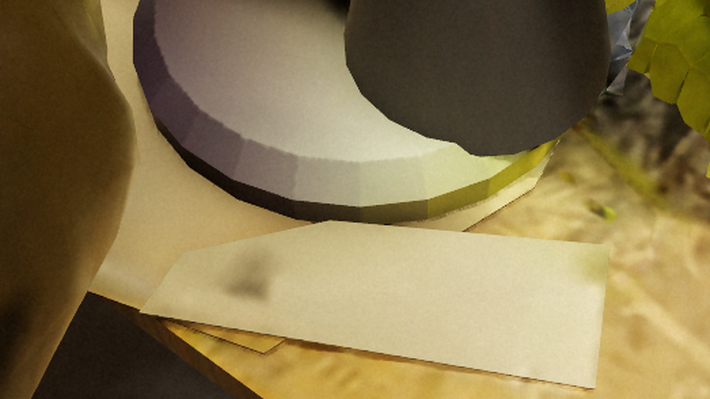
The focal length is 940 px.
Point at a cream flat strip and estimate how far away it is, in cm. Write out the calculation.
Position in the image: (383, 289)
Edge pixels: (168, 271), (602, 317)
Size in pixels = √((602 − 168)² + (317 − 271)²) = 436 px
Real size ≈ 11.8 cm
Depth = focal length × real size / size in pixels = 940 × 11.8 / 436 = 25.4 cm
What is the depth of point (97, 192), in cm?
10.4
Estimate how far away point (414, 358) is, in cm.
24.6
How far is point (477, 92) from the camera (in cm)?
24.4
